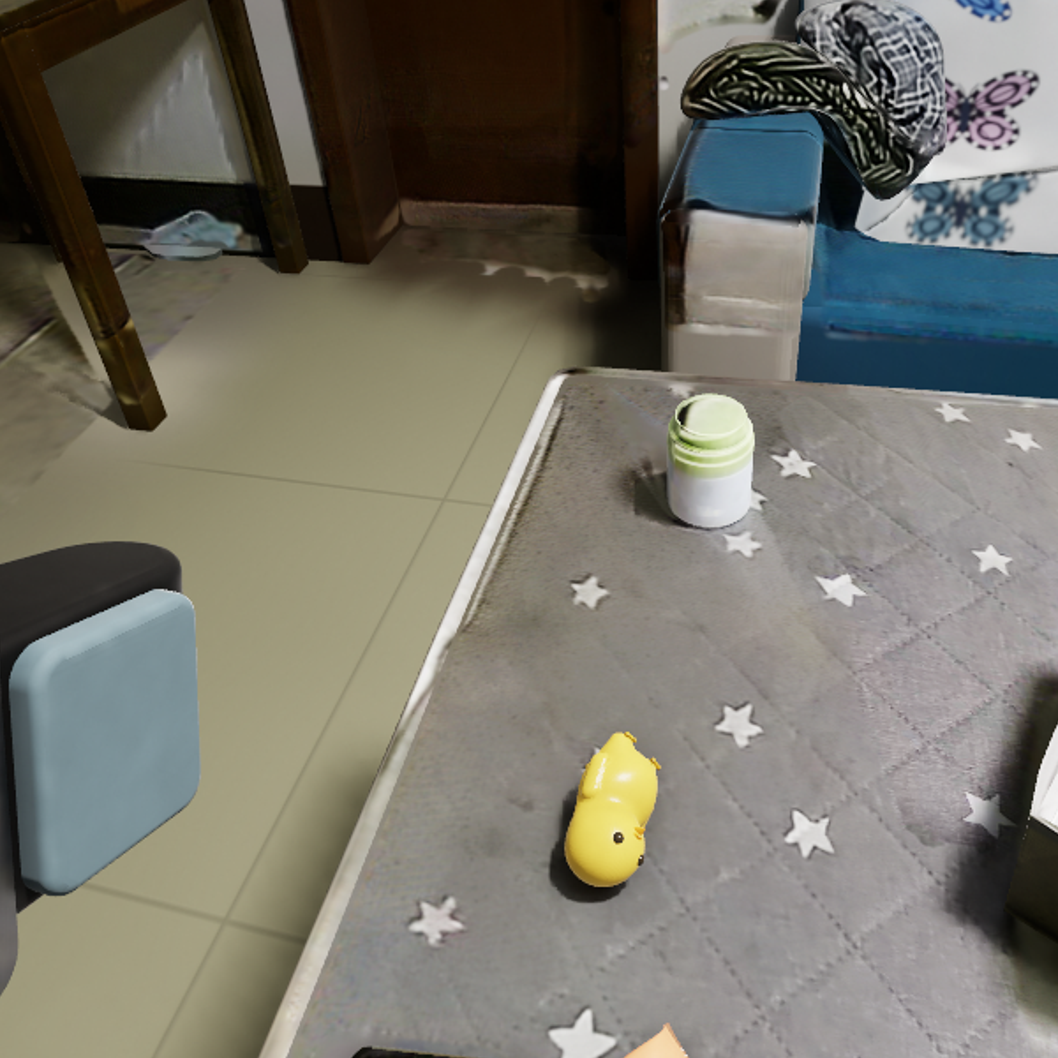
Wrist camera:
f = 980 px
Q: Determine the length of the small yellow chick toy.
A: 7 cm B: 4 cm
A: A: 7 cm
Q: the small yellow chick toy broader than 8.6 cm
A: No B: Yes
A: A: No
